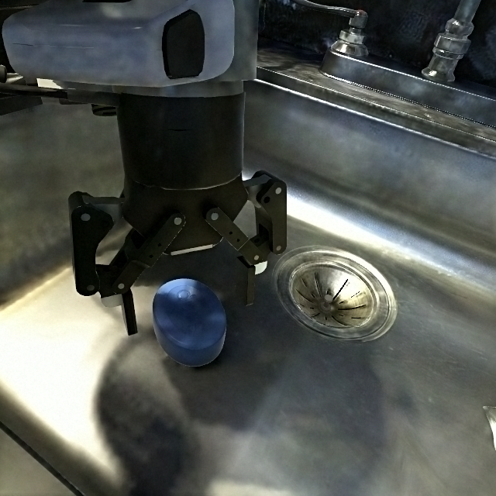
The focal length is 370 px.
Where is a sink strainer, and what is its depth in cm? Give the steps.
Pixel: (354, 304)
Edge pixels: (292, 275), (371, 314)
Apparent size = √((371 − 292)² + (314 − 275)²) = 88 px
Real size ≈ 8.8 cm
Distance from the camera = focal length × real size ÷ apparent size = 370 × 8.8 ÷ 88 = 37.0 cm
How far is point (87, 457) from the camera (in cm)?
23.4
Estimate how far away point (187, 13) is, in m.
0.144
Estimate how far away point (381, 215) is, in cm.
43.0
